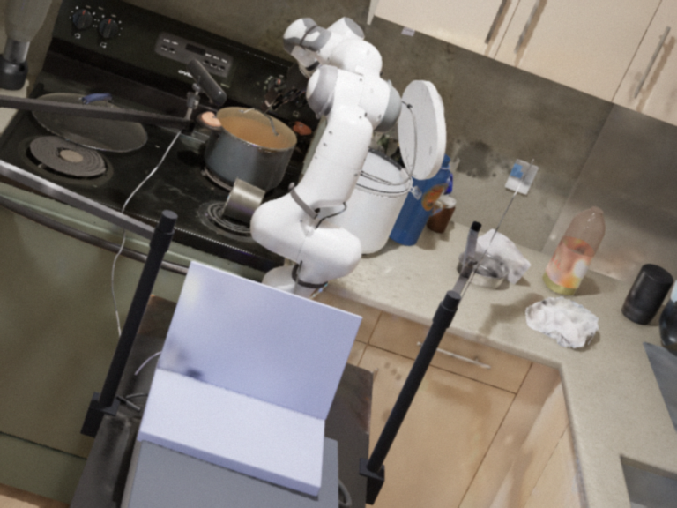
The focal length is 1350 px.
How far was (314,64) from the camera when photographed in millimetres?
3308

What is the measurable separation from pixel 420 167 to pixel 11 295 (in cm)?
111.4

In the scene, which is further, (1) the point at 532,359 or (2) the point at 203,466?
(1) the point at 532,359

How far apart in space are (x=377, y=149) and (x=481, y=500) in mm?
1027

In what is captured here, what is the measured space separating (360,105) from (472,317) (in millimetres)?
846

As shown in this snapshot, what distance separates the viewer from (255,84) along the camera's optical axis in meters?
3.72

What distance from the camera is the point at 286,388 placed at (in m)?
2.79

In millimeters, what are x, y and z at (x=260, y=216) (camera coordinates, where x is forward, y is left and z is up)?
(2949, 170, 82)

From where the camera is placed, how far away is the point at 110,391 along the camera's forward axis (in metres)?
2.82

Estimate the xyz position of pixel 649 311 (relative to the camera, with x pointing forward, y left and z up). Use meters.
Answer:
(3.847, -0.886, -0.165)

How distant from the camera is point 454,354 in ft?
11.59

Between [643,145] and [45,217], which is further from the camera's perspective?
[643,145]

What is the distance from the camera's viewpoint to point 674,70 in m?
3.51

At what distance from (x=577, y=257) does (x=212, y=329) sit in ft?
4.61

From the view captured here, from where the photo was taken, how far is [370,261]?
3.62 metres

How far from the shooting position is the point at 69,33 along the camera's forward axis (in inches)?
144.60

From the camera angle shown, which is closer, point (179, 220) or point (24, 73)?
point (179, 220)
